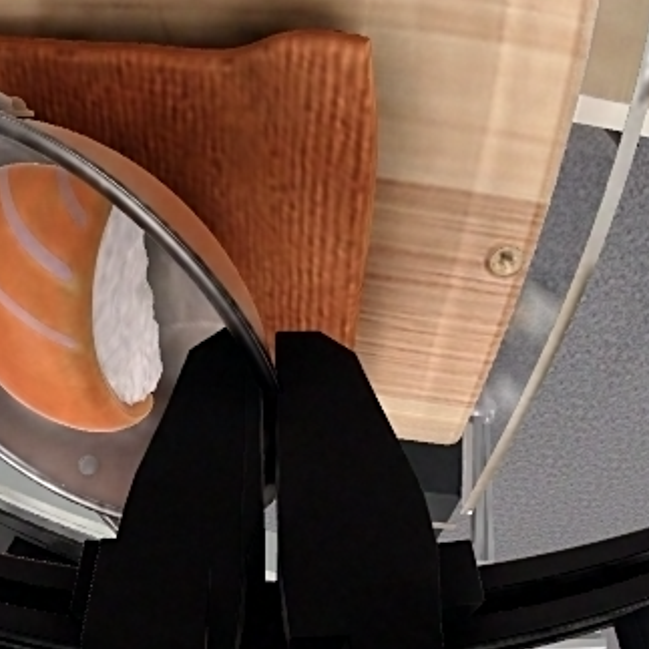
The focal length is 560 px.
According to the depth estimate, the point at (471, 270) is 5 inches from the camera.
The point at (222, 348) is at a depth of 3 inches.
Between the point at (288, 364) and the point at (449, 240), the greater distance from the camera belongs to the point at (449, 240).
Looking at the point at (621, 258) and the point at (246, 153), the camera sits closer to the point at (246, 153).
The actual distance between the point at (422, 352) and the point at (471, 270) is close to 1 inch.
